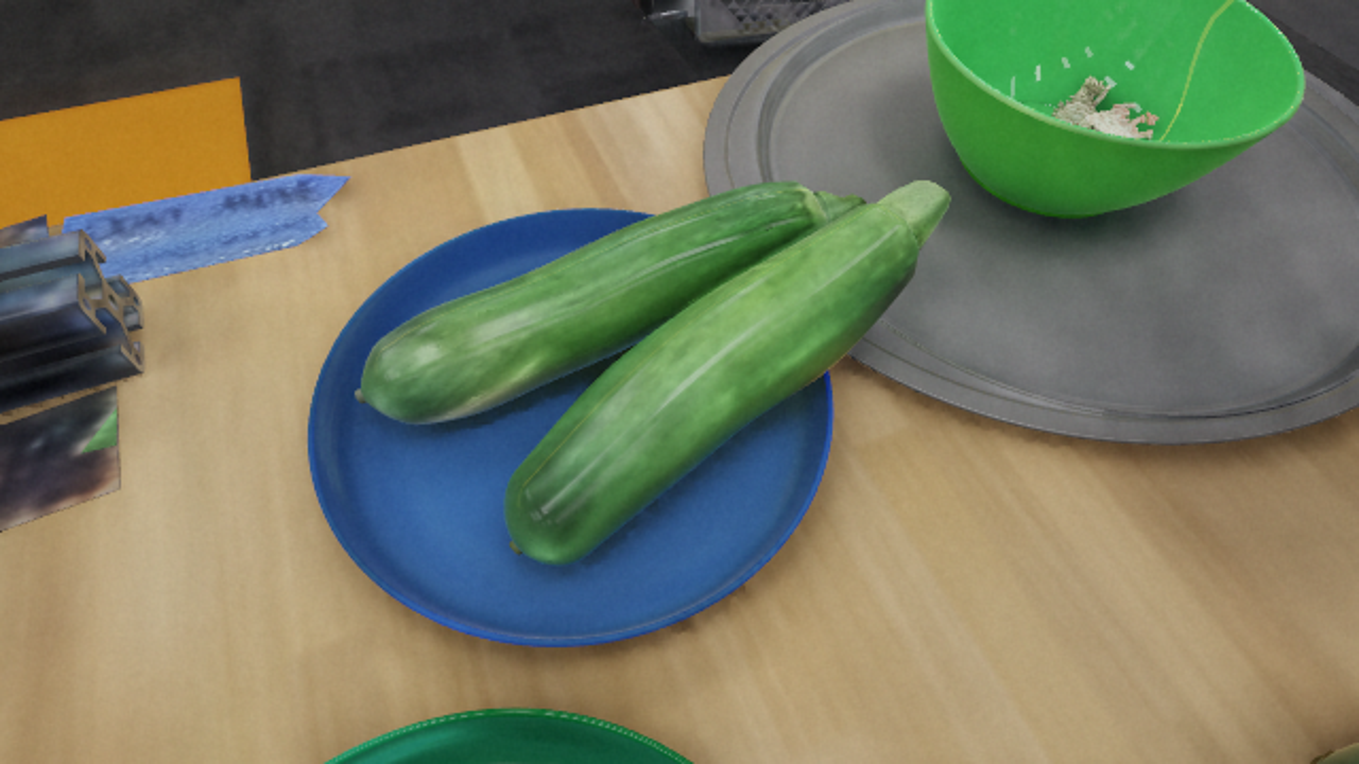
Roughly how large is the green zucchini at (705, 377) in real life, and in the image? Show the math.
True size ≈ 19.0 cm
Endpoints: (507, 530), (946, 192)
Apparent size = √((946 - 507)² + (530 - 192)²) = 554 px
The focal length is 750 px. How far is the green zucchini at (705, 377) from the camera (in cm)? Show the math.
Depth = focal length · true size / apparent size = 750 · 19.0 / 554 = 25.7 cm
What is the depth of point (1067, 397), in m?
0.298
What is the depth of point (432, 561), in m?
0.249
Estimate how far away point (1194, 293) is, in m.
0.333
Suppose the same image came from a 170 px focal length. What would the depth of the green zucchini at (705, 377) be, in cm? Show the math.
Depth = focal length · true size / apparent size = 170 · 19.0 / 554 = 5.8 cm
